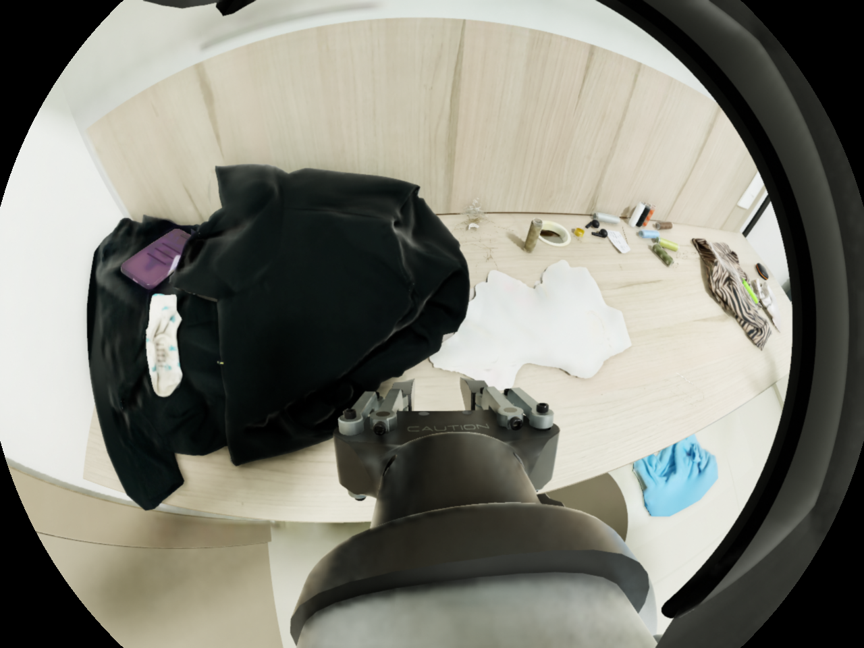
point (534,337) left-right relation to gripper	Right
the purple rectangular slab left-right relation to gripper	Left
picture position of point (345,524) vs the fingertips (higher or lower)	Lower
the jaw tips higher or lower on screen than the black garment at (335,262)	Lower
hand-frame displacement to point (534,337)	13.0 cm to the right, 1.5 cm up, 14.7 cm forward
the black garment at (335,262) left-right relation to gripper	Left
